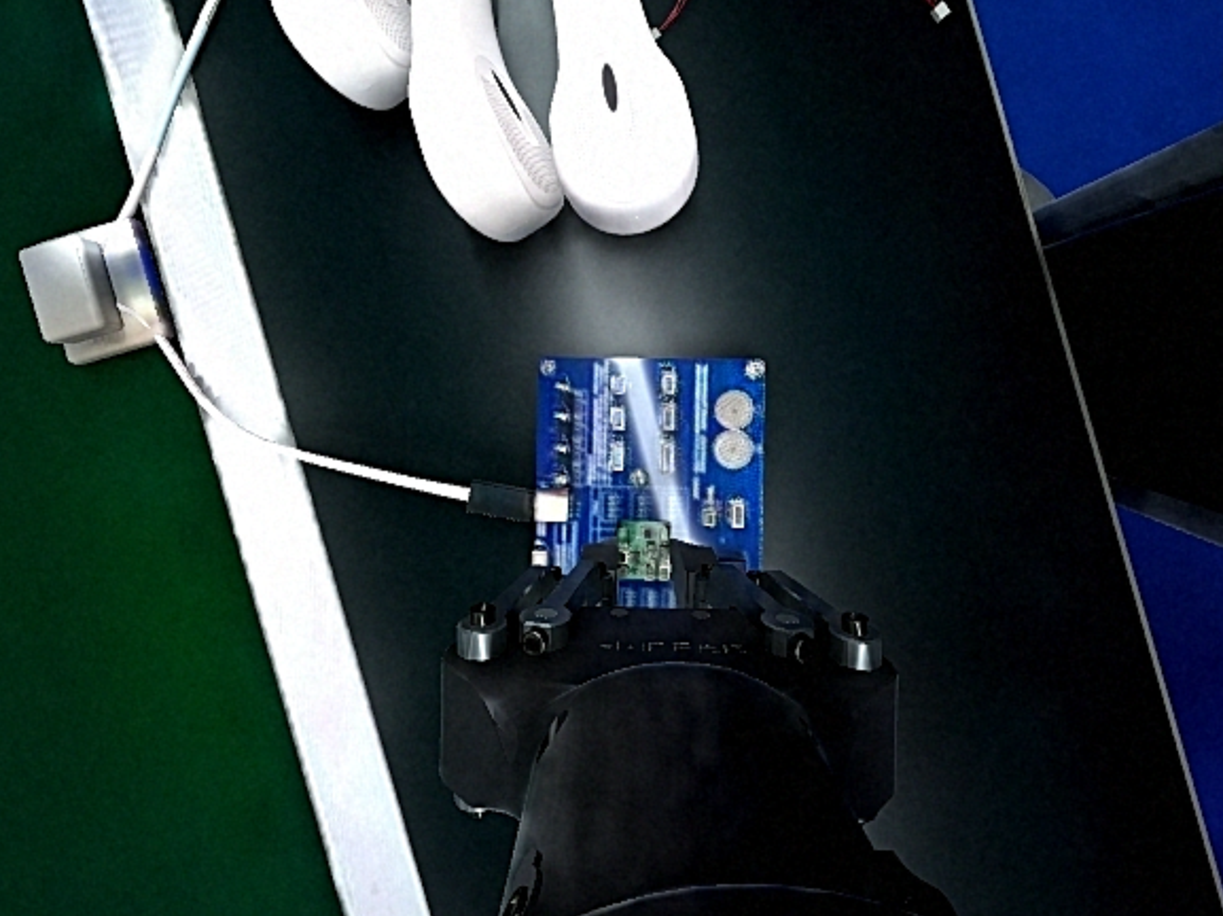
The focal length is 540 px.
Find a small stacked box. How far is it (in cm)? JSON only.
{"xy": [77, 316], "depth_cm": 23.9}
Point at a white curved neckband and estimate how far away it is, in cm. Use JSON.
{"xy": [609, 51], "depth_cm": 22.8}
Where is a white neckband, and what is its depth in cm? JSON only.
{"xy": [497, 145], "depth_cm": 19.4}
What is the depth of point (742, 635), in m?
0.121
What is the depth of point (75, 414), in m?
0.262
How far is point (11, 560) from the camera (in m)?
0.262
